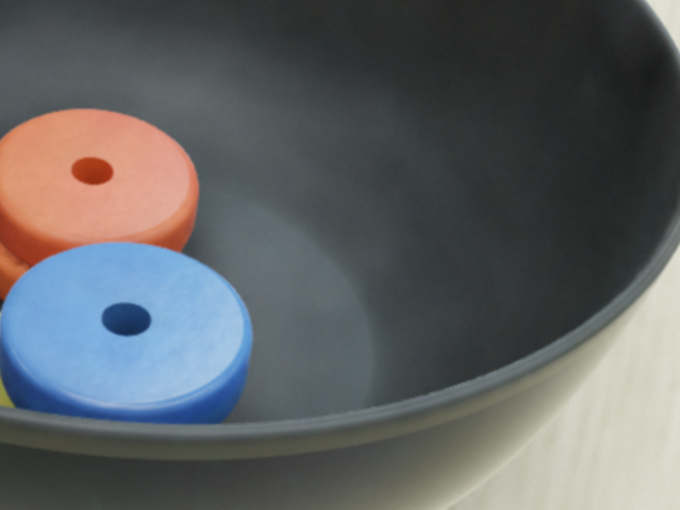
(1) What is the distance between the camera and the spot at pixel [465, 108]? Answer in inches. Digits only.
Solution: 12.1
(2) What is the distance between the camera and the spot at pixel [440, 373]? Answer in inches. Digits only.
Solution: 11.1
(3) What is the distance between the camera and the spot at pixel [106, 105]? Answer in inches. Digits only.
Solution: 12.8
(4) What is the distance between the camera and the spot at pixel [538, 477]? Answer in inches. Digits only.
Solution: 10.9
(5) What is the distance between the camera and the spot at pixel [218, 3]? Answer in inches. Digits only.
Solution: 12.8
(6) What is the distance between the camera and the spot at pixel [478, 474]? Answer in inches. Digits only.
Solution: 8.6
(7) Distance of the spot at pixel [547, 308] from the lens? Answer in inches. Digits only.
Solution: 10.9
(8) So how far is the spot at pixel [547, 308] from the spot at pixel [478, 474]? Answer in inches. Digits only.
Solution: 2.5
